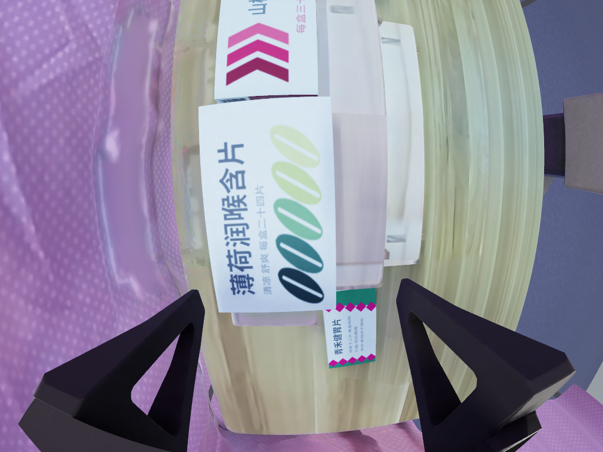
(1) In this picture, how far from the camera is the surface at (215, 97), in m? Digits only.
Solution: 0.144
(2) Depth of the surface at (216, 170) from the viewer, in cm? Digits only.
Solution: 14.9
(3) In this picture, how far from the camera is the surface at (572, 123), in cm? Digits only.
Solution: 26.9
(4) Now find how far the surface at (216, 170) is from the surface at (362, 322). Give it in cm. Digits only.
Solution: 29.6
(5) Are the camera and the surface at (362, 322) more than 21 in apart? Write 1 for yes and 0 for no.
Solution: 0
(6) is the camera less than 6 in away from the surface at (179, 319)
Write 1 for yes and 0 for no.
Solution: 1
